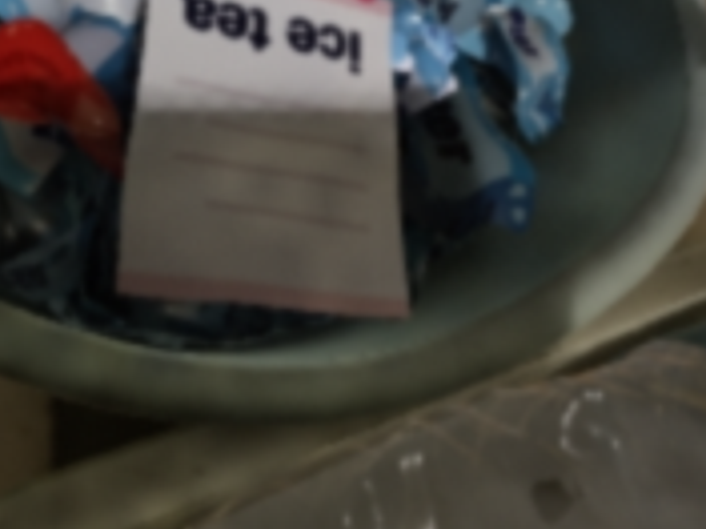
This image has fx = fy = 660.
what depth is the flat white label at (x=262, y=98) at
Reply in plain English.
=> Estimated at 189mm.
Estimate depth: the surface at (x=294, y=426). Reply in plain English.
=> That's 169mm.
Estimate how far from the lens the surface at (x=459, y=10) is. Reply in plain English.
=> Roughly 280mm.
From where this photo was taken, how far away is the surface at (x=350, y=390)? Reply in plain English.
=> 173mm from the camera.
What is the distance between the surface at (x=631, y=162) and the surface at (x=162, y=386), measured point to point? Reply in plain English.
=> ~202mm
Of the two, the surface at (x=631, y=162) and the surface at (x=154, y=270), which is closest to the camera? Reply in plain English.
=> The surface at (x=154, y=270), by the look of it.
